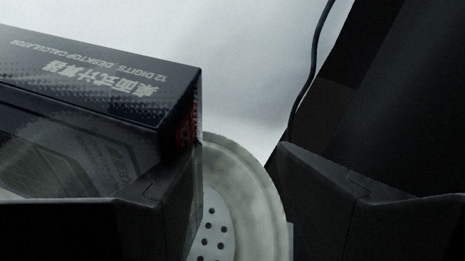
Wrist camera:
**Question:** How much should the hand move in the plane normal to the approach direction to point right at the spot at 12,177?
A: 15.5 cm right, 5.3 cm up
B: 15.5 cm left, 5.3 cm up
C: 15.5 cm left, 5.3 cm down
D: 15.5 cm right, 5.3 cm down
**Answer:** C: 15.5 cm left, 5.3 cm down

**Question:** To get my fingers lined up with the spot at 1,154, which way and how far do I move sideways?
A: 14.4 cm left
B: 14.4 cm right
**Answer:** A: 14.4 cm left

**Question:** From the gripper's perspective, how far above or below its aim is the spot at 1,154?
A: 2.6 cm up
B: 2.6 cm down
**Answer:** B: 2.6 cm down

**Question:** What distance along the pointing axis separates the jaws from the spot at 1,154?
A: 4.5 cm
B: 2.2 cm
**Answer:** A: 4.5 cm

